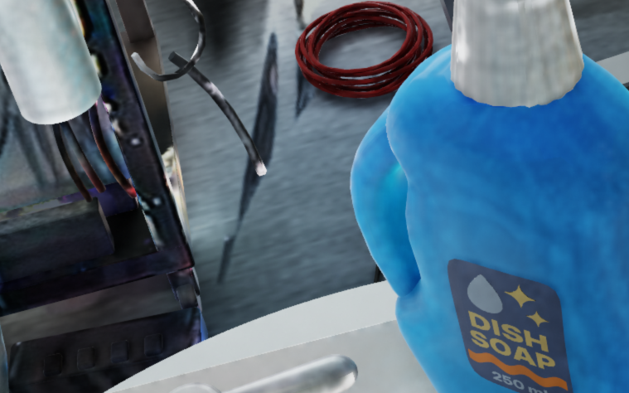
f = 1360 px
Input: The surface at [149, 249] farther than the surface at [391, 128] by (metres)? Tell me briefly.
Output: About 1.670 m further away.
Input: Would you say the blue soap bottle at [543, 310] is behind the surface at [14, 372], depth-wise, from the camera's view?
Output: no
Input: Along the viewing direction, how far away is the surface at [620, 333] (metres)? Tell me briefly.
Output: Estimated at 0.271 m.
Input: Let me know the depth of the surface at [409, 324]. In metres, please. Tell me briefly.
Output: Depth: 0.311 m.
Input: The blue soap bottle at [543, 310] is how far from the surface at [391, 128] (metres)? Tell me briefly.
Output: They're about 0.047 m apart.
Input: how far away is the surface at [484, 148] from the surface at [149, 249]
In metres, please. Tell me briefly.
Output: Best guess: 1.711 m.
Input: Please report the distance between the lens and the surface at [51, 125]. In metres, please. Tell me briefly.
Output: Roughly 1.856 m from the viewpoint.
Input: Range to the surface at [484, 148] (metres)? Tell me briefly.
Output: About 0.255 m from the camera.
